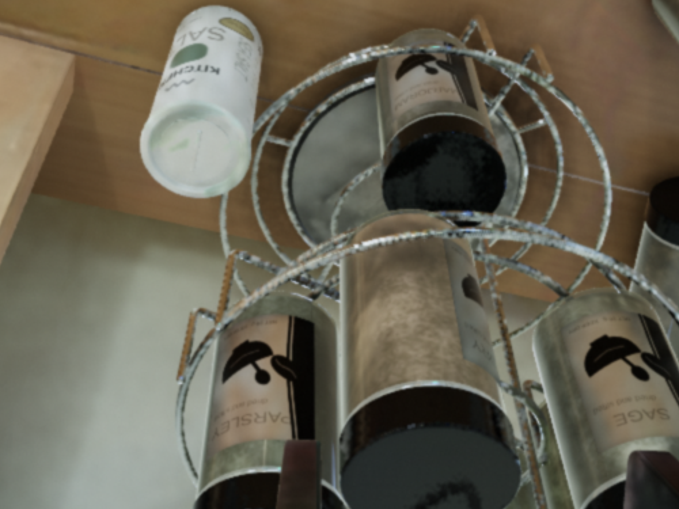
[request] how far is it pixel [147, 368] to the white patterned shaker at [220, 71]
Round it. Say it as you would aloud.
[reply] six inches
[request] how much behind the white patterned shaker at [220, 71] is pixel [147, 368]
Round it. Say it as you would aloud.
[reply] three inches
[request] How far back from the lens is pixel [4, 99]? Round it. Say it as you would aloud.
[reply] fourteen inches
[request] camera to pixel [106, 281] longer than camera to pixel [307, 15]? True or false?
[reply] true
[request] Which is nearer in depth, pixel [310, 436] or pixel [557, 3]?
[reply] pixel [310, 436]
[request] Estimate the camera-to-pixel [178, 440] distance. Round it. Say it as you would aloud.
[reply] eleven inches
